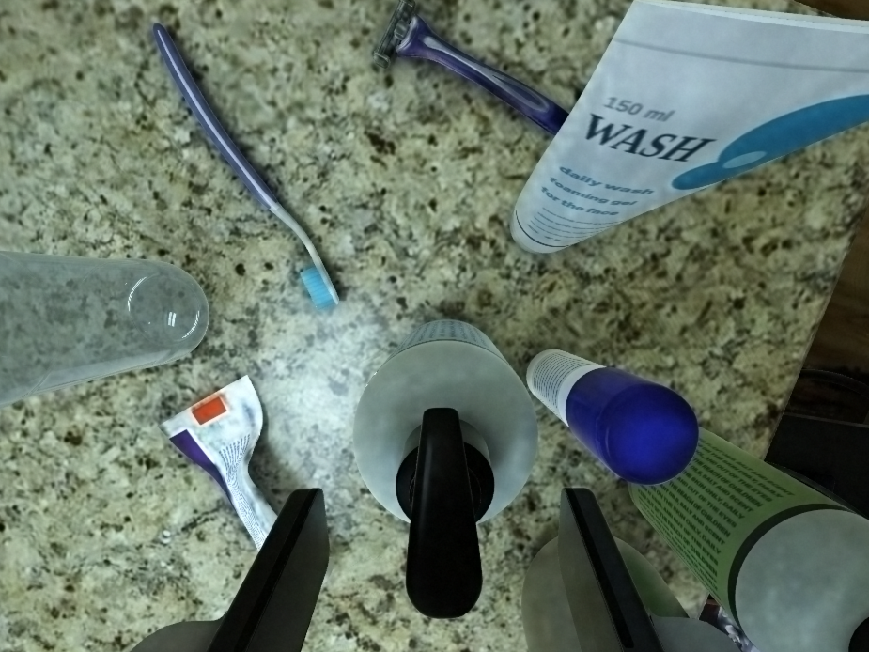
The gap between the jaw tips and the purple razor at (532, 101) is about 0.219 m.
Pointing the fingers straight at the clear bottle at (104, 333) calls for a shift of 0.143 m left and 0.014 m up.
Along where the gripper points, the separation between its tips and the toothbrush at (320, 296) is 0.152 m.
Along the tool axis, the clear bottle at (104, 333) sits beyond the tool tip by 0.082 m.
Between the surface at (404, 516) and the surface at (708, 129), the closer to the fingers is the surface at (404, 516).
